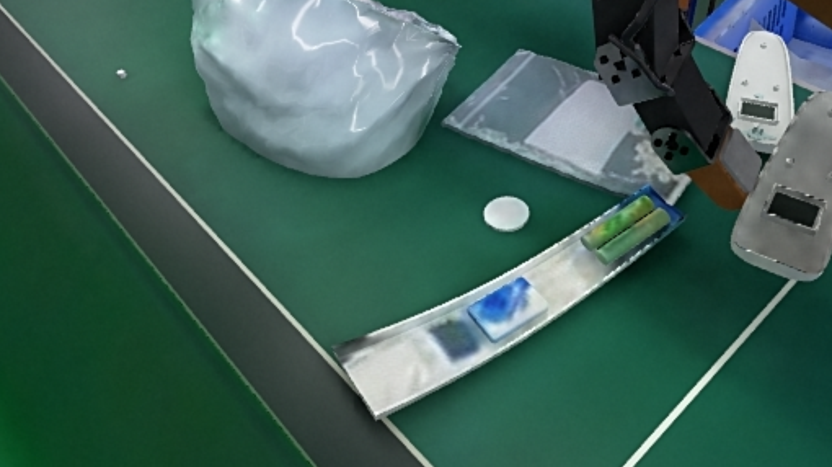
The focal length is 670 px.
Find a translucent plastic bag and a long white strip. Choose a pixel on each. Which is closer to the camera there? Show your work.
Translucent plastic bag: at (312, 92), depth: about 39.1 cm
Long white strip: at (635, 227), depth: about 35.4 cm
Compare the depths: 35.4 < 39.1
Closer to the camera: long white strip
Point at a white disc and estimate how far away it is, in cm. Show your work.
Location: (500, 213)
Edges: (484, 213), (528, 213)
Apparent size = 528 - 484 = 44 px
Actual size: about 2.5 cm
Depth = focal length * actual size / apparent size = 670 * 2.5 / 44 = 38.1 cm
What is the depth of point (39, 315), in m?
0.349
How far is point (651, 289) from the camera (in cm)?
34.5
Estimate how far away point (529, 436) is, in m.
0.292
